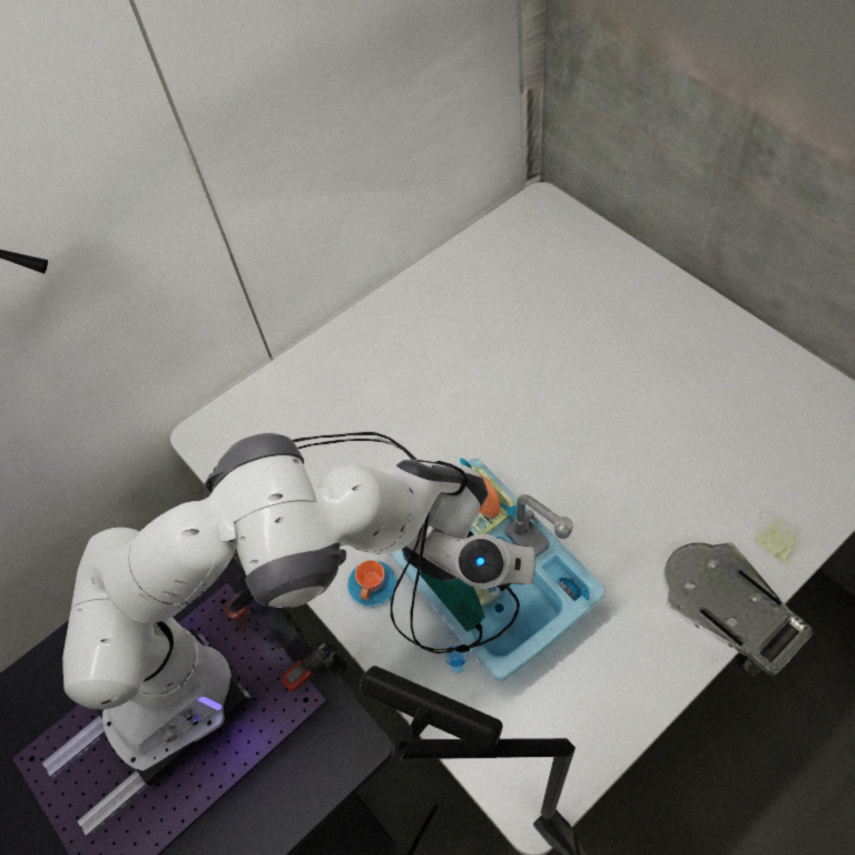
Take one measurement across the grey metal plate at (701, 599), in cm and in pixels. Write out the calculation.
Physical size ~ 16.1 cm
Opposite edges: (704, 633), (761, 576)
Size in pixels = sqrt((761 - 704)**2 + (633 - 576)**2) = 81 px
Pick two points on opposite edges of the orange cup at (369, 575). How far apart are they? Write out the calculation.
Physical size ~ 6.5 cm
Opposite edges: (369, 560), (369, 593)
Size in pixels = 593 - 560 = 33 px
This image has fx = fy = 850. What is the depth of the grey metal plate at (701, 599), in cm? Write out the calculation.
Depth = focal length * physical size / size in pixels = 850 * 16.1 / 81 = 169.0 cm
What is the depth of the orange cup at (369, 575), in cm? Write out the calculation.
Depth = focal length * physical size / size in pixels = 850 * 6.5 / 33 = 167.4 cm
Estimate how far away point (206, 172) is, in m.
1.613
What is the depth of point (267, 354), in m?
2.058
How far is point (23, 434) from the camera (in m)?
1.709
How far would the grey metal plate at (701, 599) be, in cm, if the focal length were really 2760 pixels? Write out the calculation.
Depth = focal length * physical size / size in pixels = 2760 * 16.1 / 81 = 548.6 cm
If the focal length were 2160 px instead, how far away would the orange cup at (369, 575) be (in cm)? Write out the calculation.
Depth = focal length * physical size / size in pixels = 2160 * 6.5 / 33 = 425.5 cm
